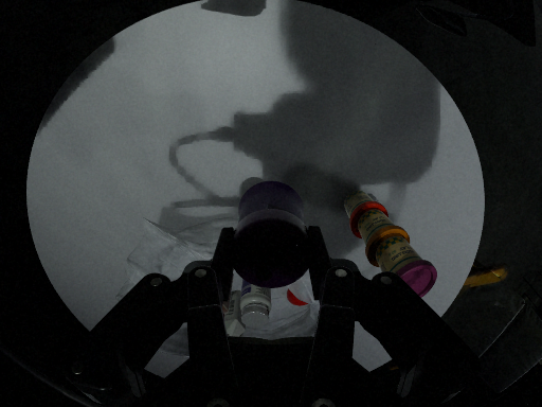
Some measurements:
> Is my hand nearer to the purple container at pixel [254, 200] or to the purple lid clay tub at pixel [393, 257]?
the purple container
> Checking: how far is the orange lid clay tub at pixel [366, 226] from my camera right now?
25.9 centimetres
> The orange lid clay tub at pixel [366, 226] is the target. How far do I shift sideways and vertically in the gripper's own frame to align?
10.6 centimetres to the right, 5.6 centimetres down
